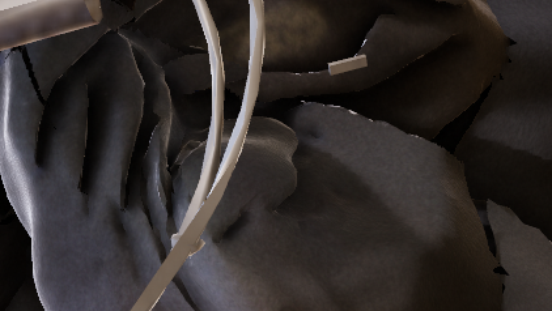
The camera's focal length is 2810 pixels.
<question>What depth would a depth sensor at the camera report for the spot at (162, 195), in millimetres?</question>
<answer>Approx. 1090 millimetres.</answer>
<question>Where along the depth axis is the spot at (510, 26), counting from the camera, in millimetres?</question>
<answer>Approx. 1254 millimetres.</answer>
<question>camera to the spot at (523, 190) distance pls
Measure in millimetres.</question>
<answer>Approx. 1268 millimetres.</answer>
<question>What's the distance to the spot at (328, 247) from the camera position, in millimetres?</question>
<answer>Approx. 1116 millimetres.</answer>
<question>The spot at (306, 143) — depth, in millimetres?</question>
<answer>Approx. 1171 millimetres.</answer>
<question>What is the distance between the camera and the spot at (368, 246), in millimetres?</question>
<answer>Approx. 1126 millimetres.</answer>
<question>distance from the spot at (523, 190) to the spot at (510, 26), in millimetres?</question>
<answer>Approx. 75 millimetres.</answer>
